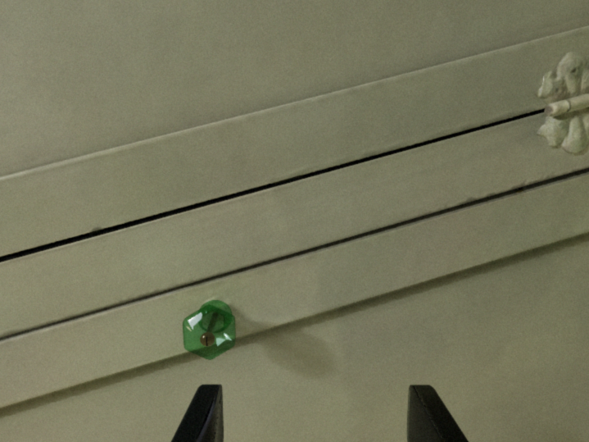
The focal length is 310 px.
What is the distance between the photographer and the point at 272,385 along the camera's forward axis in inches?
8.75

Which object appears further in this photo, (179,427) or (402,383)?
(402,383)

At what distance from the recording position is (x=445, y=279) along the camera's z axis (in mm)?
221

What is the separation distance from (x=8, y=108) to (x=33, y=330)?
0.437 ft

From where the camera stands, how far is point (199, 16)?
0.178 metres

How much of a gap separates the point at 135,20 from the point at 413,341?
0.897ft

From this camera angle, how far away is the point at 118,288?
7.68 inches

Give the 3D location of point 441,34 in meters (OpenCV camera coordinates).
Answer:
(0.092, -0.117, 0.192)

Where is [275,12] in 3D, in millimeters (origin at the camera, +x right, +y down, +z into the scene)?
(-11, -122, 181)

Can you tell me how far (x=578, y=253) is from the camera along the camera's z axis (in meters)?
0.228

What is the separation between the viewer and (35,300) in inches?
7.54

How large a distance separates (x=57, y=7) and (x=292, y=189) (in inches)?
6.41

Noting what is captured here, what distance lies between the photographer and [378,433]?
23.9 centimetres

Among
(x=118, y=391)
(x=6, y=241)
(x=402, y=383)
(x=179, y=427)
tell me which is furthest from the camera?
(x=402, y=383)

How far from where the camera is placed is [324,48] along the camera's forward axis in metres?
0.187

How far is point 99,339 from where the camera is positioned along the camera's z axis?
19.7 cm

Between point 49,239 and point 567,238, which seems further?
point 567,238

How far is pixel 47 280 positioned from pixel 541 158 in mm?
327

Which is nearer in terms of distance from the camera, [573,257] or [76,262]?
[76,262]

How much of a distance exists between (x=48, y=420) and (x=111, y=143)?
0.623 ft

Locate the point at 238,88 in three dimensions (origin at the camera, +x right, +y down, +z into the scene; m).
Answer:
(-0.033, -0.080, 0.186)

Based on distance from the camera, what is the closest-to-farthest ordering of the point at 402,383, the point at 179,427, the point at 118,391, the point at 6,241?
the point at 179,427 < the point at 6,241 < the point at 118,391 < the point at 402,383

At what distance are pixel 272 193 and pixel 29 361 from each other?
7.22 inches
